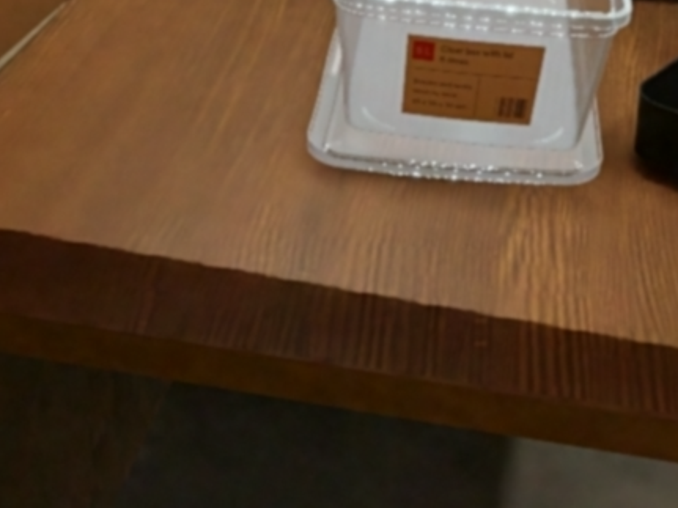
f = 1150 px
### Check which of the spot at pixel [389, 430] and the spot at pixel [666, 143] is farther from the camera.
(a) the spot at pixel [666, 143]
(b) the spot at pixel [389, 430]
b

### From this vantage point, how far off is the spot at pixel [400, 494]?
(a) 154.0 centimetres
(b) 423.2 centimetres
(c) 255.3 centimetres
a

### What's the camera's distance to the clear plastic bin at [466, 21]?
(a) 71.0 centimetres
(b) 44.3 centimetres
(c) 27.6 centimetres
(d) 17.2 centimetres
a

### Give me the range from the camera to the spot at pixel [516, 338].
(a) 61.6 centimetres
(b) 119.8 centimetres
a

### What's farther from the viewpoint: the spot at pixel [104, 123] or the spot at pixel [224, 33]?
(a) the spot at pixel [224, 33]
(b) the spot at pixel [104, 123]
a

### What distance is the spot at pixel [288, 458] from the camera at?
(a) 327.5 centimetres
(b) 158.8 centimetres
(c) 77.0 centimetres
b

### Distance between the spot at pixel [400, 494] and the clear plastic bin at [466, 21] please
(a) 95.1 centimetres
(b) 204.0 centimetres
a

